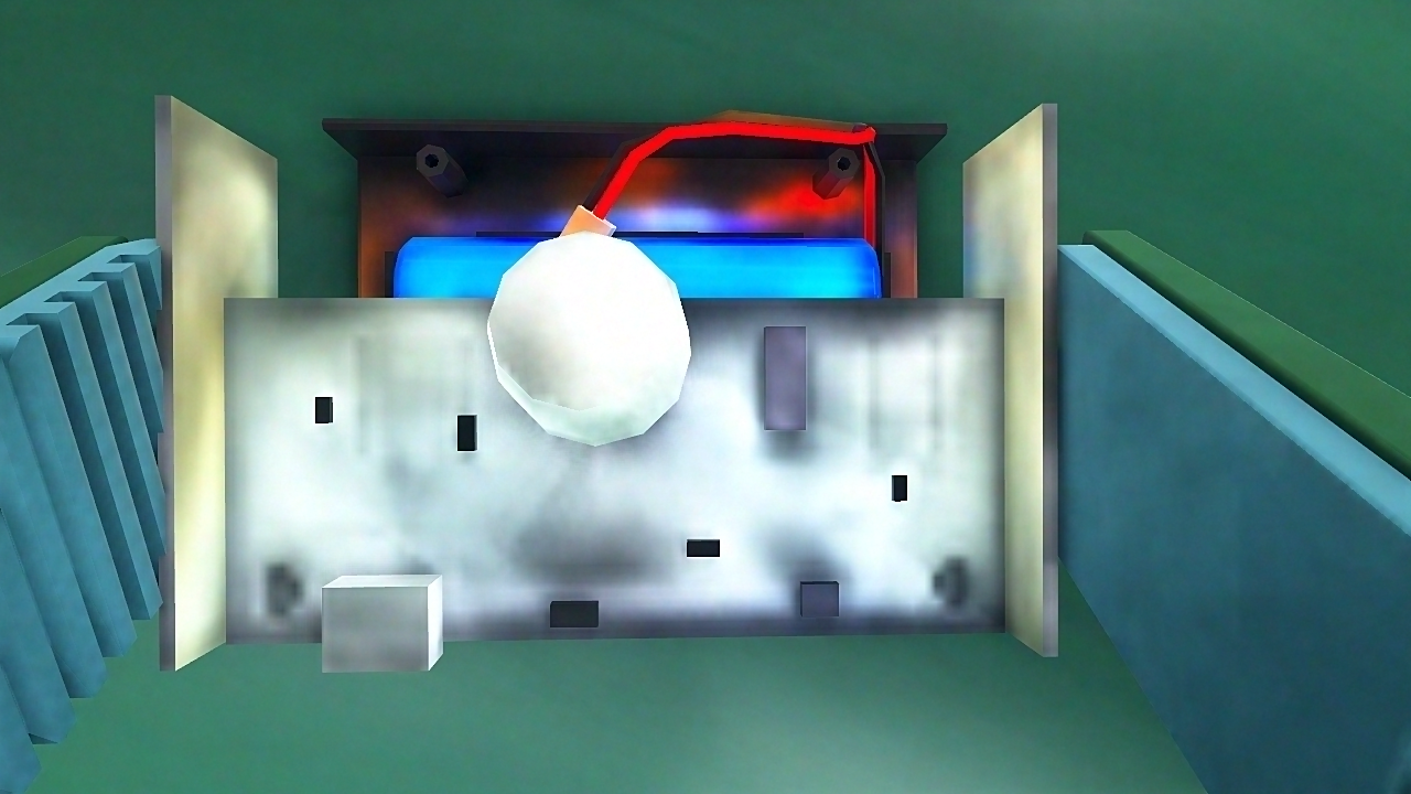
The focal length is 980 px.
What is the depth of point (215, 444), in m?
0.08
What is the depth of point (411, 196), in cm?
14.6
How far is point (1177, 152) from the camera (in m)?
0.16
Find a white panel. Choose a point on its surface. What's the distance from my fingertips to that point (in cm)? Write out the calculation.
Where the fingertips would meet: at (619, 374), depth ≈ 8.2 cm
White panel: at (836, 469), depth ≈ 8.5 cm
Forward = object depth - fingertip depth = 8.5 - 8.2 = 0.3 cm
Right of the fingertips ≈ 1.9 cm
Down from the fingertips ≈ 0.8 cm
Total distance = √(forward² + right² + down²) = √(0.3² + 1.9² + 0.8²) = 2.1 cm
